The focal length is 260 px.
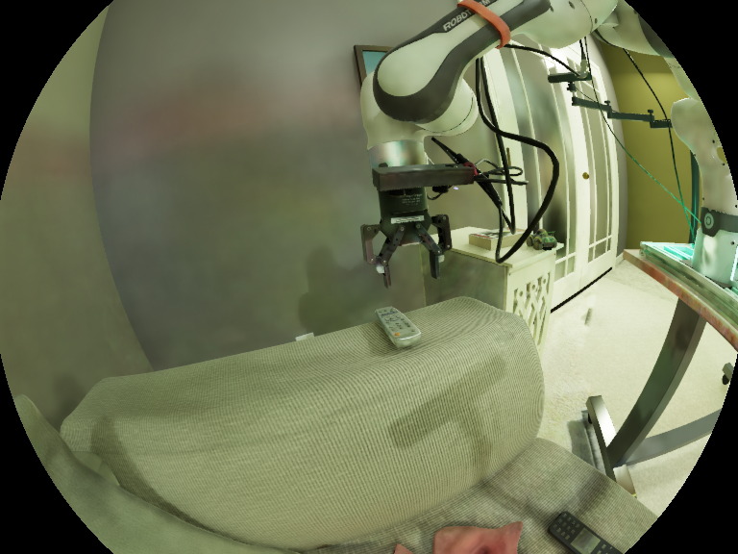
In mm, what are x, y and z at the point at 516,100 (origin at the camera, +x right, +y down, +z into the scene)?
(782, -935, 997)

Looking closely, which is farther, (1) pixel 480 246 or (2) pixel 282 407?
(1) pixel 480 246

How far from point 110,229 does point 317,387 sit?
0.945 meters

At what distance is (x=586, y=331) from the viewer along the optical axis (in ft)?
4.002

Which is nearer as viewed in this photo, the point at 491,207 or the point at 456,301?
the point at 456,301

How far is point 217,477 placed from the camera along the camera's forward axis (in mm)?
231

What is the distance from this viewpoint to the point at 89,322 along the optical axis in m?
0.454

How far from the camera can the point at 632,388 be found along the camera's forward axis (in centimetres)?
70.7

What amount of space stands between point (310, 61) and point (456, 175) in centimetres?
80.6

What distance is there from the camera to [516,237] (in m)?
0.634

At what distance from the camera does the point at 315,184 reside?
32.15 inches

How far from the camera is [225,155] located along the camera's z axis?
0.688 m

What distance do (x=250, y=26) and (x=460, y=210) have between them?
3.730ft

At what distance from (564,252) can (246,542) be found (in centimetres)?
201.7

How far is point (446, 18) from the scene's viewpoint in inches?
6.57

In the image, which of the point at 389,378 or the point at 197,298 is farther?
the point at 197,298

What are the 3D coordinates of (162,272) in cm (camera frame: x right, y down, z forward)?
(-71.5, -1.5, 70.3)
